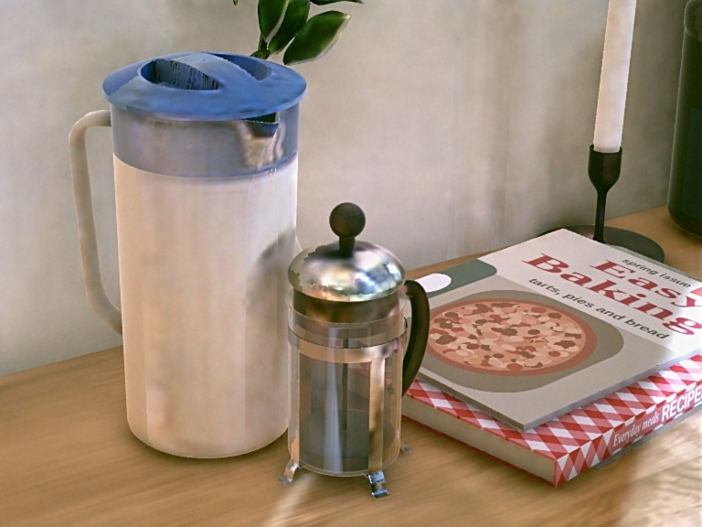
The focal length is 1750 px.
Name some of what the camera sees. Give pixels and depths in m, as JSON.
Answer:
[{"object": "cookbook", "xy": [534, 368], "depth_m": 1.214}, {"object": "white pitcher", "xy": [181, 360], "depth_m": 1.111}, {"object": "french press", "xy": [362, 414], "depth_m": 1.085}, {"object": "white candle", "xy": [605, 138], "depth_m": 1.423}, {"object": "red checkered book", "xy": [588, 444], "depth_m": 1.130}]

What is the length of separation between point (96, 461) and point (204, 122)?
0.24 metres

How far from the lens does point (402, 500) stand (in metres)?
1.10

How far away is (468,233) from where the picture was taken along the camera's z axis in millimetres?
1464

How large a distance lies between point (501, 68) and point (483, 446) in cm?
38.8

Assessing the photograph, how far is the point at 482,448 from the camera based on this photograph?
1155mm

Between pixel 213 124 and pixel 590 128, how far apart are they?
541 mm

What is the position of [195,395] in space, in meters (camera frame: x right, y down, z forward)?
(-0.100, 0.085, 1.120)

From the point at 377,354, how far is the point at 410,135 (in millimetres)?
358

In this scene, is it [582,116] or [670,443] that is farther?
[582,116]

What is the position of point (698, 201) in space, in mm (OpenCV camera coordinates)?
(298, -53, 1497)

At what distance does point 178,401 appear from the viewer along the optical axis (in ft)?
3.69

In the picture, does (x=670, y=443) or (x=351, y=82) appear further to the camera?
(x=351, y=82)

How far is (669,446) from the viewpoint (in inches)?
46.13

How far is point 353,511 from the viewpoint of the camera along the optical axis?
42.75 inches

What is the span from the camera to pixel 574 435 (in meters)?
1.14

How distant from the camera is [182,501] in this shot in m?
1.09

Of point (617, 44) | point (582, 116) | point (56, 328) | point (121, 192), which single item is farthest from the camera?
point (582, 116)
